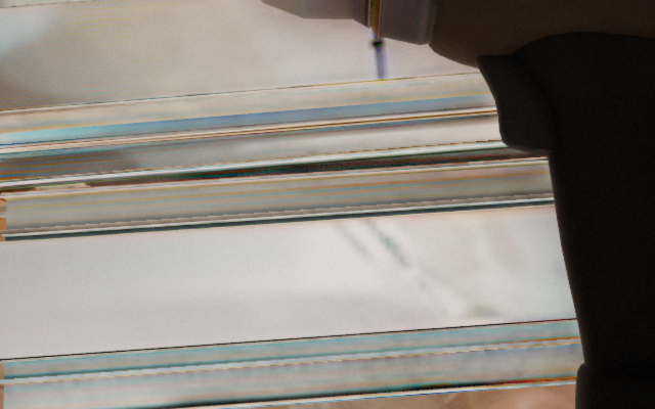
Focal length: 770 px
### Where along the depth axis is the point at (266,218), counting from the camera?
29.2 cm.

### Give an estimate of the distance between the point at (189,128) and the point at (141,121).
1.9 cm.

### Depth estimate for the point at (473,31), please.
23.8 cm.

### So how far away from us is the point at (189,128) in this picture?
30.1 cm.

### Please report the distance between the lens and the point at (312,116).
30.2 cm.

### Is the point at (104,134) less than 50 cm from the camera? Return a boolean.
True

